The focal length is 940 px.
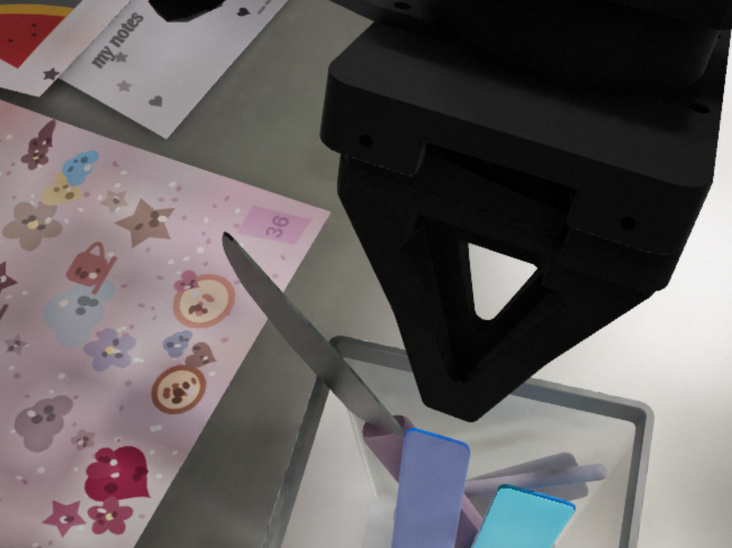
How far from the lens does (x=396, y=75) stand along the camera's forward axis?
159 millimetres

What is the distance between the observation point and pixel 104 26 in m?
0.506

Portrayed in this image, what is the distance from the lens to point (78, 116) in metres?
0.479

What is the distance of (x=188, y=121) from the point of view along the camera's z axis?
474 mm

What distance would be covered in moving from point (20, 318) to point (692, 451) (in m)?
0.290

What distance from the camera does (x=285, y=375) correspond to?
0.398m

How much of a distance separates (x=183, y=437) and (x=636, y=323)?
197 mm

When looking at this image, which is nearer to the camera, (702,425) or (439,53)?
(439,53)

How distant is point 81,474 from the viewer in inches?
14.87

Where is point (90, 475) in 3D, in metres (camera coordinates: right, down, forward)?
(-0.110, 0.081, 0.377)

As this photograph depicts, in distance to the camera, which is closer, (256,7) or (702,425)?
(702,425)

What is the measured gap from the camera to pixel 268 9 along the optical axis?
0.508m

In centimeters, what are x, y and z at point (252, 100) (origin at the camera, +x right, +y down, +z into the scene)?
(-5.8, -8.8, 47.9)

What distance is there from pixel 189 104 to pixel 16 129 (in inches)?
3.44

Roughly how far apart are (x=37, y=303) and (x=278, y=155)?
132 mm

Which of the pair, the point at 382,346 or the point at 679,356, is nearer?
the point at 382,346

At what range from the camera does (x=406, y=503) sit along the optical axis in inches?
11.03
